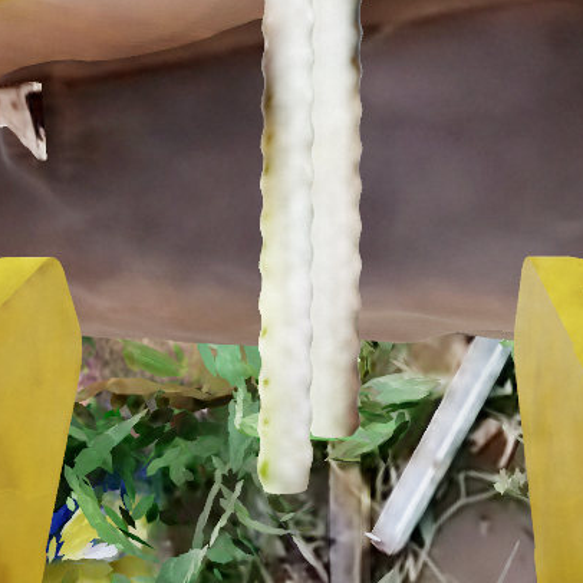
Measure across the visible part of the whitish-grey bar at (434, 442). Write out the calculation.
Actual size ~ 4.5 cm
Edges: (422, 436), (455, 454)
Size in pixels = sqrt((455 - 422)**2 + (454 - 436)**2) = 38 px
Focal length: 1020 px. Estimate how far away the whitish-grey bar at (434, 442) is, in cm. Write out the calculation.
Depth = focal length * actual size / size in pixels = 1020 * 4.5 / 38 = 120.8 cm
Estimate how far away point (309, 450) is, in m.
0.160
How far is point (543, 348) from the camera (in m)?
0.091
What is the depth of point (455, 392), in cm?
119.5
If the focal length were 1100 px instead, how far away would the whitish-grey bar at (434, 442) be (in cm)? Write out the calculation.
Depth = focal length * actual size / size in pixels = 1100 * 4.5 / 38 = 130.3 cm
